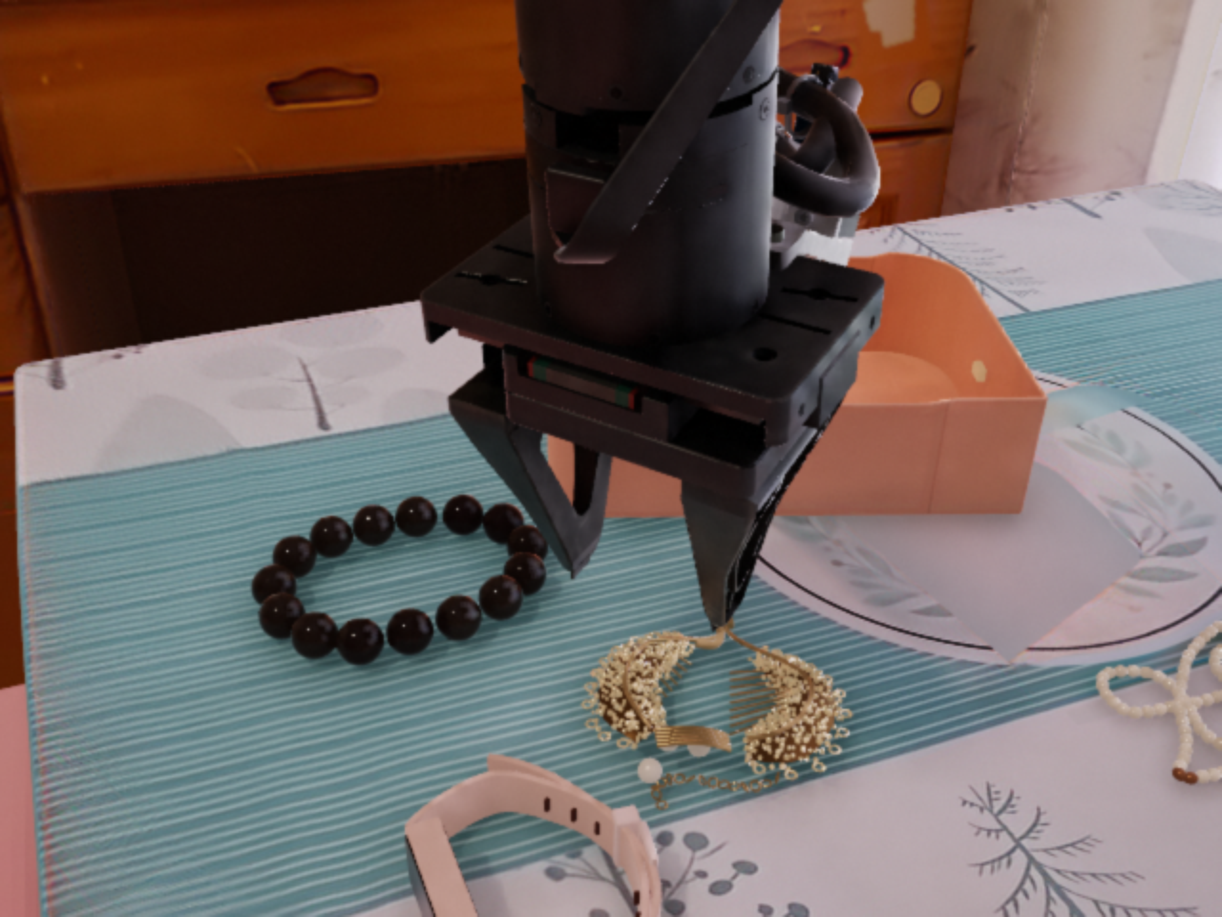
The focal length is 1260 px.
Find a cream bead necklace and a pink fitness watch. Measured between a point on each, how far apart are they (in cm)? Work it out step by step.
Cream bead necklace: at (1192, 778), depth ≈ 37.1 cm
Pink fitness watch: at (443, 874), depth ≈ 31.6 cm
Difference in the image plane ≈ 21.3 cm
Depth difference = 37.1 - 31.6 = 5.5 cm
Straight-line distance = sqrt(difference in the image plane^2 + depth difference^2) = sqrt(21.3^2 + 5.5^2) = 22.0 cm
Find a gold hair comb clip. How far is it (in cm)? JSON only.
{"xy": [818, 703], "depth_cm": 38.0}
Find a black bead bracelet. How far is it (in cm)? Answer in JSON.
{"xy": [279, 610], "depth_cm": 41.4}
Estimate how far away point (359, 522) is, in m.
0.46
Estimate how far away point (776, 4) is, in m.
0.22
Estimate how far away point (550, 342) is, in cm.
29.7
